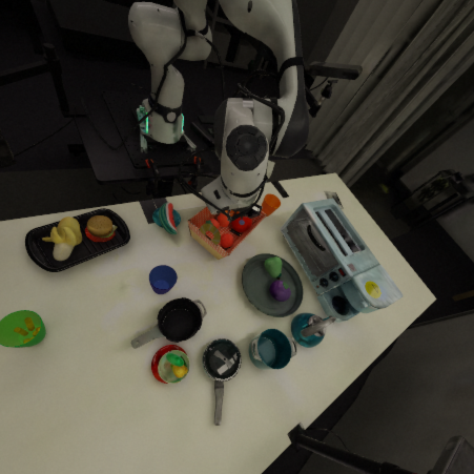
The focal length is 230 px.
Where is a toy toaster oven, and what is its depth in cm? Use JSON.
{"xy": [323, 251], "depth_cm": 82.8}
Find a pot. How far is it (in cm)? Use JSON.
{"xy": [172, 318], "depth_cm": 68.2}
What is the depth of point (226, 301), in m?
0.779
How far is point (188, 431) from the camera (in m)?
0.575
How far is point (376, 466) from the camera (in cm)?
43.8
